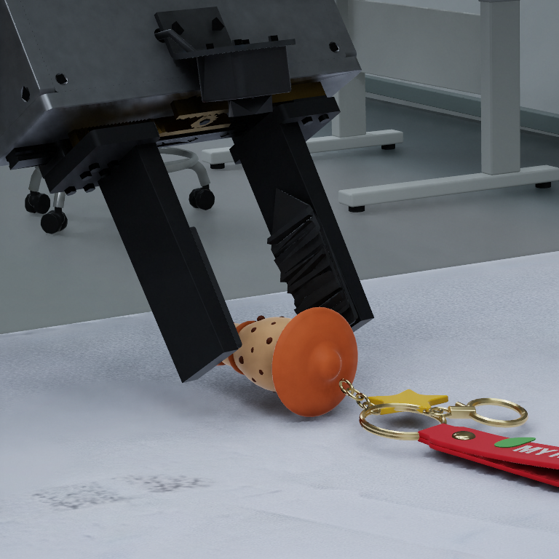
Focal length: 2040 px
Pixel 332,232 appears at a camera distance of 73.2 centimeters.
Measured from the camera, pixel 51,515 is 61.7 centimeters away.
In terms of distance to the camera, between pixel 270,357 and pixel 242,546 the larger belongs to pixel 270,357.
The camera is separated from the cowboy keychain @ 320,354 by 69.8 centimeters.
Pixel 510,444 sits 64.6 centimeters from the camera.
